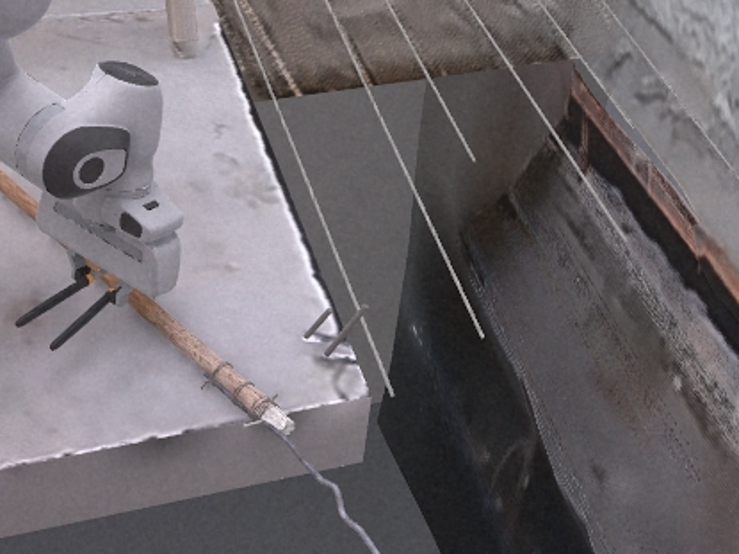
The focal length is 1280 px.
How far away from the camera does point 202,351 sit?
1.556 metres

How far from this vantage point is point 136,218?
143.6 centimetres

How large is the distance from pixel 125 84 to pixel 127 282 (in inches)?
9.75

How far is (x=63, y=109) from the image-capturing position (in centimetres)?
135.9

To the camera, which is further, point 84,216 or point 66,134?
point 84,216

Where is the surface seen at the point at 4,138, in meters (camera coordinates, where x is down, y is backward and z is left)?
(-0.149, -1.361, 0.391)

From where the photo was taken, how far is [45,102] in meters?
1.365

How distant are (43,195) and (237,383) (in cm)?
32.5

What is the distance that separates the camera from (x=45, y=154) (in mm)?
1330

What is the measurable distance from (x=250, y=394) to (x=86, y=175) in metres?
0.333

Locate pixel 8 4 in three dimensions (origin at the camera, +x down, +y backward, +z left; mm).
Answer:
(-249, -1163, 331)

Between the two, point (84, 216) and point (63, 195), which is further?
point (84, 216)

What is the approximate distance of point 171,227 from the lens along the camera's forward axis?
1.462 meters

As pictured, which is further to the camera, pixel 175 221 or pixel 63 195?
pixel 175 221

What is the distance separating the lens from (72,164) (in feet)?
4.387

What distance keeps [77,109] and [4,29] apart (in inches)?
7.11

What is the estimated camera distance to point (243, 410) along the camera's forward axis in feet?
4.978
